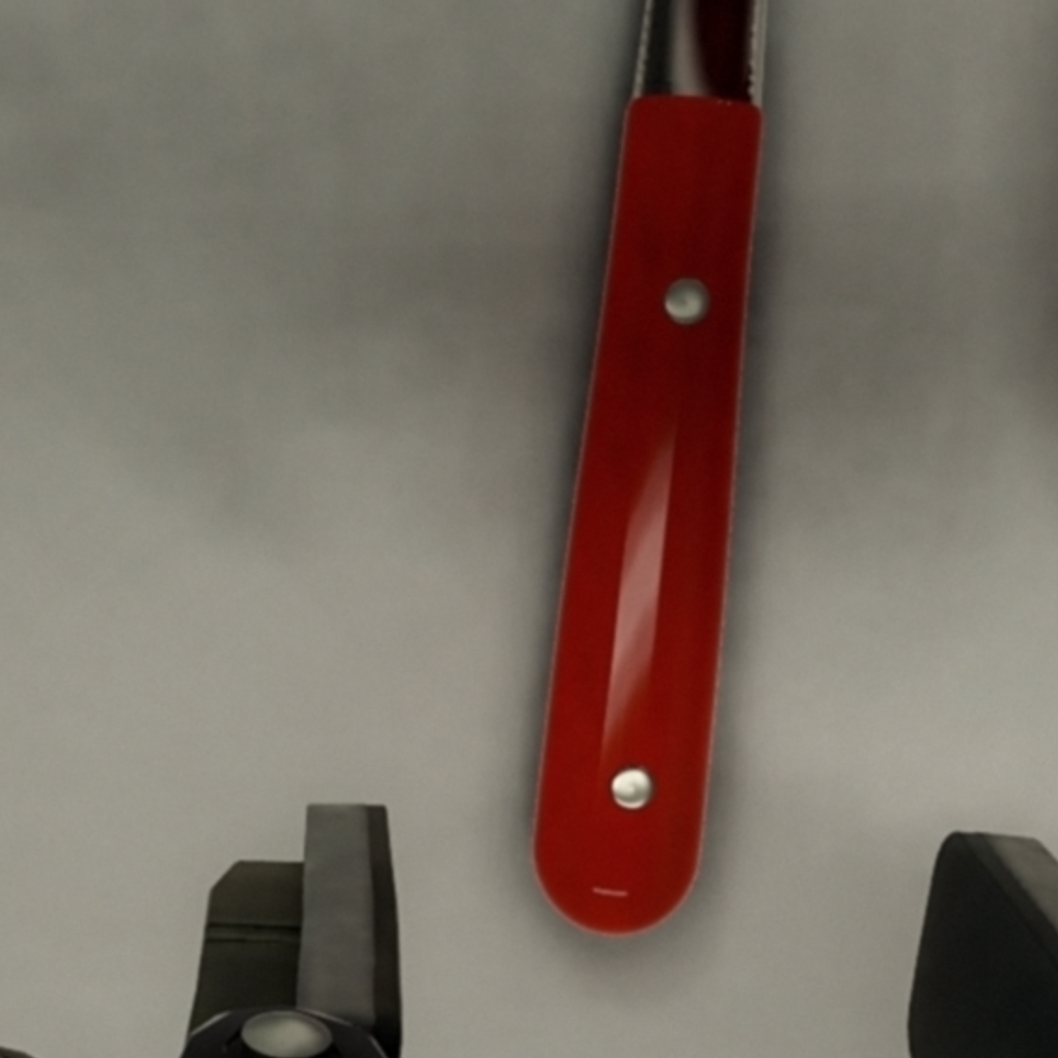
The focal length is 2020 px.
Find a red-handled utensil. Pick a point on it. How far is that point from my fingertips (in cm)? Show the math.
Where the fingertips would meet: pixel (649, 921), depth ≈ 16.6 cm
Red-handled utensil: pixel (601, 732), depth ≈ 21.1 cm
Ahead = object depth - fingertip depth = 21.1 - 16.6 = 4.5 cm
Right of the fingertips ≈ 0.4 cm
Down from the fingertips ≈ -1.5 cm
Distance = sqrt(ahead^2 + right^2 + down^2) = sqrt(4.5^2 + 0.4^2 + (-1.5)^2) = 4.8 cm
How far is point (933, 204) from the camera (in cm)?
21.6
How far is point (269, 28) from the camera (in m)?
0.215
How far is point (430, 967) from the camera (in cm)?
22.7
